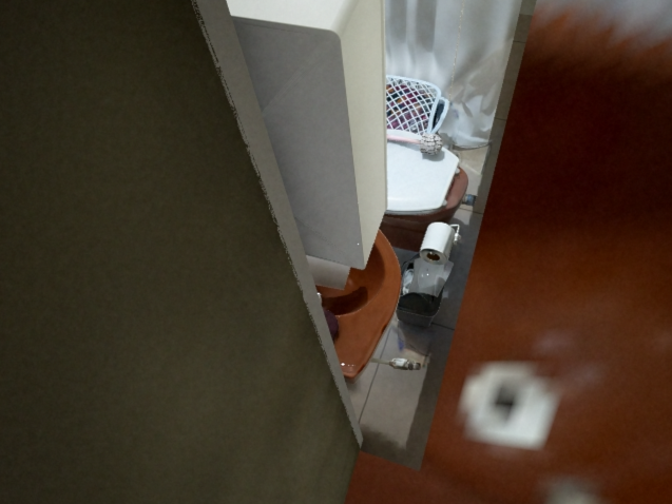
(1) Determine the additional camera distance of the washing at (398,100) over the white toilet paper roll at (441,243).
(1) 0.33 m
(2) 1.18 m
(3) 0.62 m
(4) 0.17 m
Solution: 3
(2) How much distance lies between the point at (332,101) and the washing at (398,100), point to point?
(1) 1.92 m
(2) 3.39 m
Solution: 1
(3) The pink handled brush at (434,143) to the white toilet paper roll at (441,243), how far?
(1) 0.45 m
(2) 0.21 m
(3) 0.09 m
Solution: 1
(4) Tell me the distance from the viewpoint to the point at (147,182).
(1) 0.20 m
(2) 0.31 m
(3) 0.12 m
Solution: 2
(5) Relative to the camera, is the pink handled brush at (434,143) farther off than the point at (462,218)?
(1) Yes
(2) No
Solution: 2
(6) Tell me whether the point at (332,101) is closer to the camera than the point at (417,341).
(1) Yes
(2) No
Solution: 1
